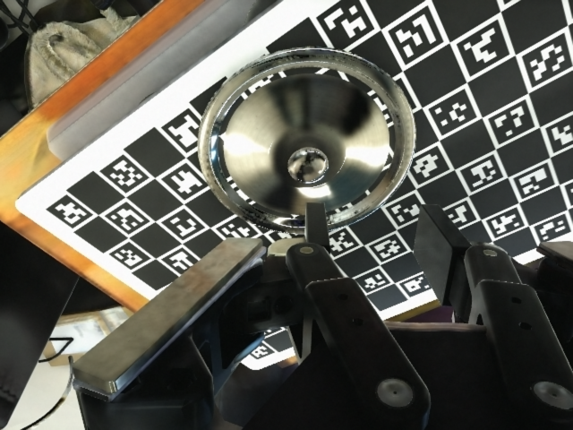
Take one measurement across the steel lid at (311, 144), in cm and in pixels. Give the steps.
Actual span ≈ 7.5 cm
Endpoints: (223, 144), (389, 144)
Apparent span = 389 − 223 = 166 px
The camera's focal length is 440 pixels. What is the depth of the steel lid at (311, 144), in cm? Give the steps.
Depth = focal length × actual span / apparent span = 440 × 7.5 / 166 = 19.9 cm
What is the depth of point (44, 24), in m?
0.696
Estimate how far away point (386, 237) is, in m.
0.241
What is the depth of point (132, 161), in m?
0.203
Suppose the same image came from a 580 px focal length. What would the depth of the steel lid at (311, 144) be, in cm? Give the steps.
Depth = focal length × actual span / apparent span = 580 × 7.5 / 166 = 26.2 cm
